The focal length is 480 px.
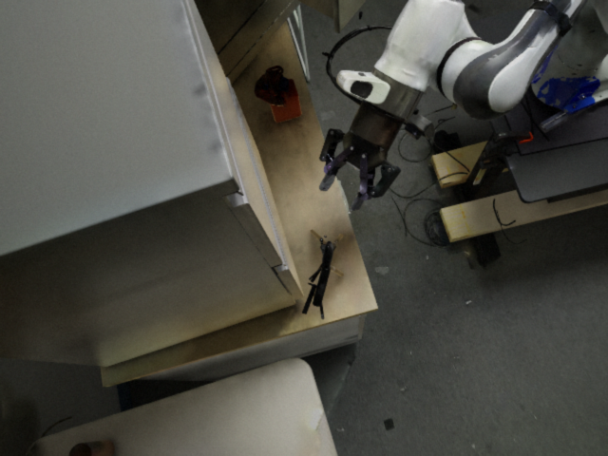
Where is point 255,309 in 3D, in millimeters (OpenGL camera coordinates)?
(-103, -171, -1018)

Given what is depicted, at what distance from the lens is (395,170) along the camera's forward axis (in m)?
0.766

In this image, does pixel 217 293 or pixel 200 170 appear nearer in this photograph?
pixel 200 170

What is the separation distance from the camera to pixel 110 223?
1.524 ft

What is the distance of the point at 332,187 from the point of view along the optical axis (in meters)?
1.183

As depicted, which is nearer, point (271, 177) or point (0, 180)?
point (0, 180)

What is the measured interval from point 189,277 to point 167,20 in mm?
340

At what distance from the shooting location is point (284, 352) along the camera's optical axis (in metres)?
1.582

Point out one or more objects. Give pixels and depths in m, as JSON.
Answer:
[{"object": "black tripod", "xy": [317, 288], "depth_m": 0.906}]

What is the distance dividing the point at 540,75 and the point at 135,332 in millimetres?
1201

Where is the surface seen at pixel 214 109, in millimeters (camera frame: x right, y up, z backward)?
(-90, 119, -485)

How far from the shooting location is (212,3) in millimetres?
1069

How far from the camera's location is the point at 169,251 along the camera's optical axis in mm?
575

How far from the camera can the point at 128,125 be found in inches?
19.17

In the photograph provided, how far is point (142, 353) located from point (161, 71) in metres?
0.765

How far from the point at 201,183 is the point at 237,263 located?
0.258 meters

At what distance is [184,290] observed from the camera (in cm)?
73.8
